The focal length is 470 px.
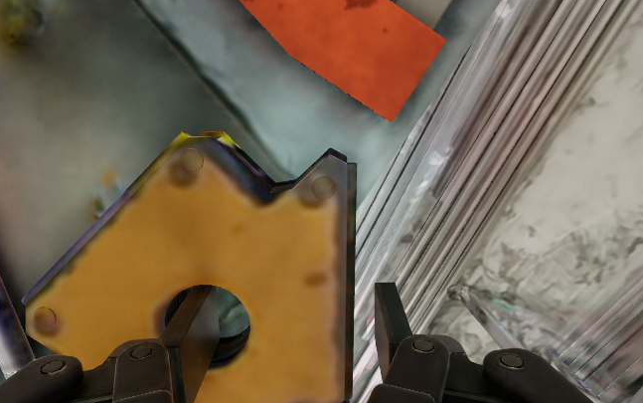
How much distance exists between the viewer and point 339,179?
0.14m

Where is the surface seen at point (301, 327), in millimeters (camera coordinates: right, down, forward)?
(-7, 41, 155)

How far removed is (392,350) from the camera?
0.391 feet

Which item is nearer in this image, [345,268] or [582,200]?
[345,268]

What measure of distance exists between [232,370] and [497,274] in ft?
3.34

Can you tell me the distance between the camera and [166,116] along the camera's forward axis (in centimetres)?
15.5

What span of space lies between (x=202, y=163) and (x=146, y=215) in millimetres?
25

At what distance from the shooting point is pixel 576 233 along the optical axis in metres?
1.05

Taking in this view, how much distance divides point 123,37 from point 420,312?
1.03 metres

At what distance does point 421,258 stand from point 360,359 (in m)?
0.29

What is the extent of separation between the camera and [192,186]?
0.14 m

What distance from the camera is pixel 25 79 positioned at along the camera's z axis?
0.15 meters

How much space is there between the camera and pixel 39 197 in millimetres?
164

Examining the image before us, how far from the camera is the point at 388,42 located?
5.03 inches

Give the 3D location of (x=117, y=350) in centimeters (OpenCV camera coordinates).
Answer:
(-5.3, 3.9, 12.3)

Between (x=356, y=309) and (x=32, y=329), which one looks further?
(x=356, y=309)

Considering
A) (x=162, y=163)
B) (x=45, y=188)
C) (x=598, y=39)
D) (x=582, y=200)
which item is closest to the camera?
(x=162, y=163)
